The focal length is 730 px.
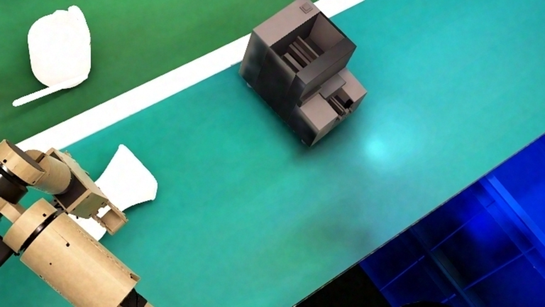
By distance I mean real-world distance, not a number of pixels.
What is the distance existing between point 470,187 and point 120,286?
0.873 m

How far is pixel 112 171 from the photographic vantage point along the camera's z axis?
112.5cm

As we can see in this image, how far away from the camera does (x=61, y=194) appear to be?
36.79 inches

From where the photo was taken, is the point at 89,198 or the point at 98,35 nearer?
the point at 89,198

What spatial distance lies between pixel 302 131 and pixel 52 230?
0.551 m

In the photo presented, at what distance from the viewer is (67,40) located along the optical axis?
1241mm

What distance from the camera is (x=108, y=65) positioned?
127.8 centimetres

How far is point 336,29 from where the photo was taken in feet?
3.965

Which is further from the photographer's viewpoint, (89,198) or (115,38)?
(115,38)

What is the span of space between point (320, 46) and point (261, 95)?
132 millimetres

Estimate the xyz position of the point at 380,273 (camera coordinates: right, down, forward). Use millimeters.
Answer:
(291, 323, 1981)

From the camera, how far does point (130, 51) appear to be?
130.0 cm

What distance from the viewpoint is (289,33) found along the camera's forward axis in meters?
1.185

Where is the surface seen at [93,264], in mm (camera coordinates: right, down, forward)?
(-192, 118, 786)

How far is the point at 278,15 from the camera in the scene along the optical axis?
119.3 cm

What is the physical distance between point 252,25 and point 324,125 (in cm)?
29.0

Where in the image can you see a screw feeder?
[313,65]

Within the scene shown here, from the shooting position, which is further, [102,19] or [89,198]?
[102,19]
